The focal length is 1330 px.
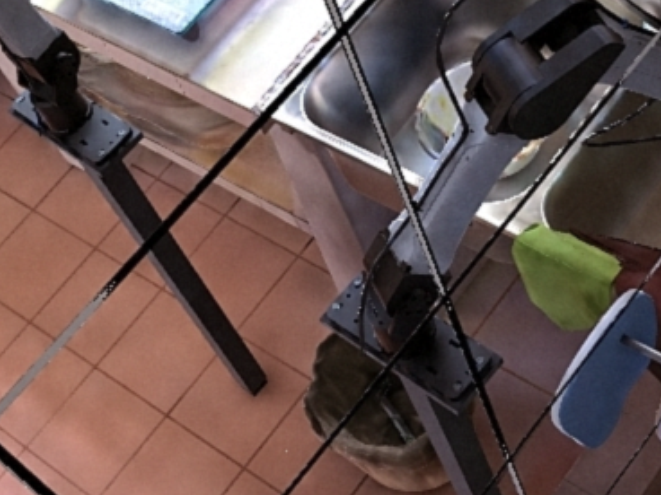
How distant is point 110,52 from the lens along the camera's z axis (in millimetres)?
1974

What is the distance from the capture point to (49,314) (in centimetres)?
269.8

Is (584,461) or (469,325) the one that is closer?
(584,461)

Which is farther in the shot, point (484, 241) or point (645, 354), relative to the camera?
point (484, 241)

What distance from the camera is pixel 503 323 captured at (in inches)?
94.53

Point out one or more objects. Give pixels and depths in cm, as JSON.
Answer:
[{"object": "green cloth", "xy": [561, 273], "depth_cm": 152.6}]

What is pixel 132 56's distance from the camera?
6.317ft

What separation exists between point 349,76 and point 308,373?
77.8 cm

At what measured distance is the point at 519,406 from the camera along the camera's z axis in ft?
7.554

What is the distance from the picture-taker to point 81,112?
1804mm

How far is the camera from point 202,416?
2.466 m

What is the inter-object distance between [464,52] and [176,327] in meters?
0.911

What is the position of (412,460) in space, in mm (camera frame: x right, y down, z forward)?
(127, 330, 2063)

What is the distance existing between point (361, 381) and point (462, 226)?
37.82 inches

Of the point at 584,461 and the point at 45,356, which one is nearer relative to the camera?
the point at 45,356

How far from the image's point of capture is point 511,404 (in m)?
2.309

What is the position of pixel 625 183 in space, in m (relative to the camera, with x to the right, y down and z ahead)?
(0.382, -0.082, 1.724)

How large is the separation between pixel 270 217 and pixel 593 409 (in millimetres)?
1575
